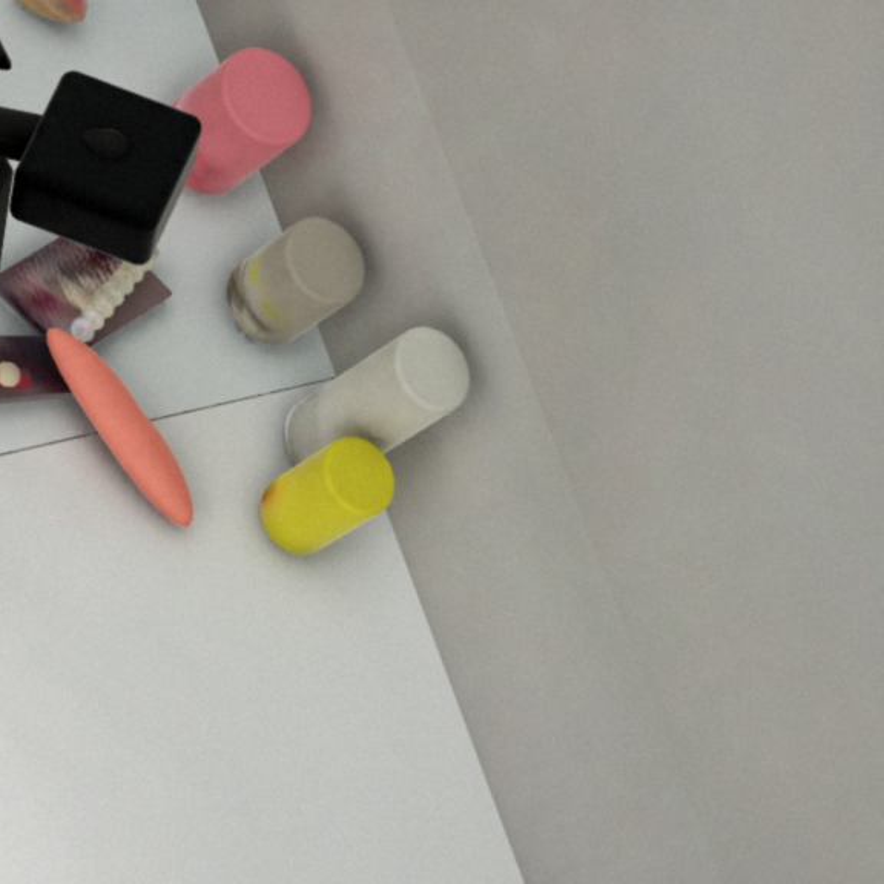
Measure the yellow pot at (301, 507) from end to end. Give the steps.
Actual size ≈ 4.8 cm
Edges: (267, 531), (386, 459)
Size in pixels = sqrt((386 - 267)^2 + (531 - 459)^2) = 139 px
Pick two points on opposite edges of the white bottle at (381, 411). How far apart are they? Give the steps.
Actual size ≈ 3.0 cm
Edges: (353, 367), (401, 443)
Size in pixels = sqrt((401 - 353)^2 + (443 - 367)^2) = 90 px
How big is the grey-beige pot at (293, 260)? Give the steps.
Actual size ≈ 4.9 cm
Edges: (236, 321), (354, 240)
Size in pixels = sqrt((354 - 236)^2 + (321 - 240)^2) = 143 px
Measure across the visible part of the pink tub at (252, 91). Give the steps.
Actual size ≈ 3.5 cm
Edges: (204, 78), (267, 162)
Size in pixels = sqrt((267 - 204)^2 + (162 - 78)^2) = 105 px
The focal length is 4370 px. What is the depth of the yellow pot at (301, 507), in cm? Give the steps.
Depth = focal length * actual size / size in pixels = 4370 * 4.8 / 139 = 150.9 cm
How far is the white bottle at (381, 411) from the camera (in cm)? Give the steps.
Depth = focal length * actual size / size in pixels = 4370 * 3.0 / 90 = 145.7 cm
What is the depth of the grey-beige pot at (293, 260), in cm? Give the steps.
Depth = focal length * actual size / size in pixels = 4370 * 4.9 / 143 = 149.7 cm
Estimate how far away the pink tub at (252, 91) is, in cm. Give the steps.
Depth = focal length * actual size / size in pixels = 4370 * 3.5 / 105 = 145.7 cm
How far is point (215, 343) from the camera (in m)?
1.47
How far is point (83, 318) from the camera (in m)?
1.44
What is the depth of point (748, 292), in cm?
133.1
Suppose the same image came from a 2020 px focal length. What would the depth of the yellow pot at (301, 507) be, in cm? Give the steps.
Depth = focal length * actual size / size in pixels = 2020 * 4.8 / 139 = 69.8 cm
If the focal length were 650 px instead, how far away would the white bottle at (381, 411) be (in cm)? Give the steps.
Depth = focal length * actual size / size in pixels = 650 * 3.0 / 90 = 21.7 cm
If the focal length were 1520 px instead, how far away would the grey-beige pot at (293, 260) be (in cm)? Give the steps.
Depth = focal length * actual size / size in pixels = 1520 * 4.9 / 143 = 52.1 cm
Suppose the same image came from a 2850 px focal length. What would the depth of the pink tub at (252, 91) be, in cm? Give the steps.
Depth = focal length * actual size / size in pixels = 2850 * 3.5 / 105 = 95.0 cm
